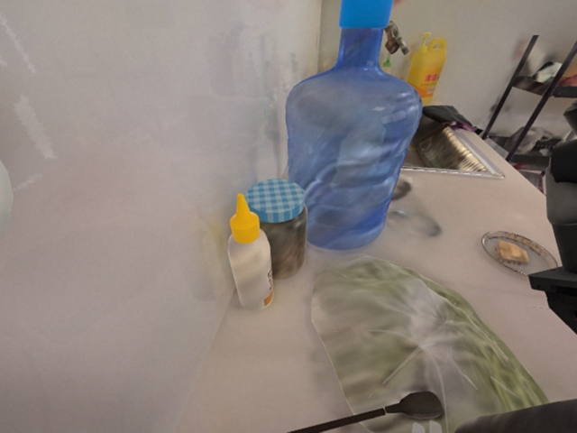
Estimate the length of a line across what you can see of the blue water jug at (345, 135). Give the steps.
Real size ≈ 16.8 cm
Opposite edges: (285, 115), (405, 156)
Size in pixels = √((405 - 285)² + (156 - 115)²) = 127 px
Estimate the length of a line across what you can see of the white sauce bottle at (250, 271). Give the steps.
Real size ≈ 4.4 cm
Opposite edges: (233, 274), (271, 268)
Size in pixels = √((271 - 233)² + (274 - 268)²) = 38 px
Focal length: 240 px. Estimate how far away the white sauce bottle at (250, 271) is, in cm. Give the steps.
Distance = focal length × real size / size in pixels = 240 × 4.4 / 38 = 27.8 cm
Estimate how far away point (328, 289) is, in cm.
31.5
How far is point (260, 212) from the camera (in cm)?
28.6
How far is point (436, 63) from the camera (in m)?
1.004
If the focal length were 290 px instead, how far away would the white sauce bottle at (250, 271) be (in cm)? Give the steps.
Distance = focal length × real size / size in pixels = 290 × 4.4 / 38 = 33.6 cm
